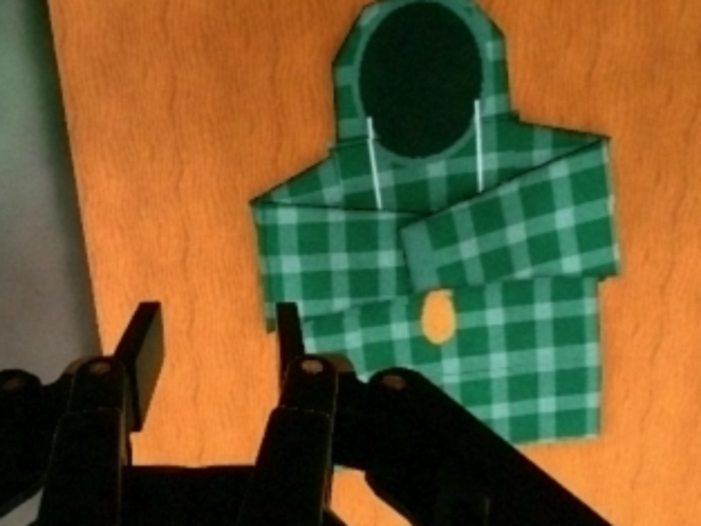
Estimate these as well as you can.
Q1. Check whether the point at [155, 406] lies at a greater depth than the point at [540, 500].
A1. Yes

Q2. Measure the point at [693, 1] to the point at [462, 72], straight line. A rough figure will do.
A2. Roughly 17 centimeters.

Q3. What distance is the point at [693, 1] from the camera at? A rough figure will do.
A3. About 40 centimeters.

